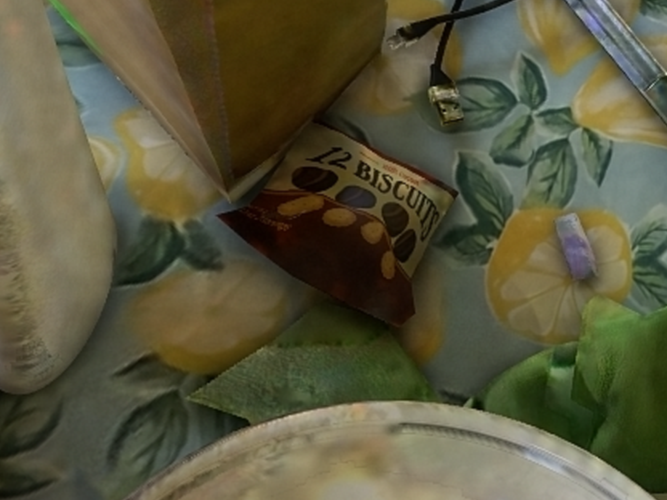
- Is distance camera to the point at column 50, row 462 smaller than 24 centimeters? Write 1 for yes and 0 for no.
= 0
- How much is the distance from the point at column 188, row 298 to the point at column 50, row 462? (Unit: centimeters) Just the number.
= 10.1
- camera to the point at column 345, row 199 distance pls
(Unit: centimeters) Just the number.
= 60.1
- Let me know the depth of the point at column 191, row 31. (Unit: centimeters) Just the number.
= 50.7
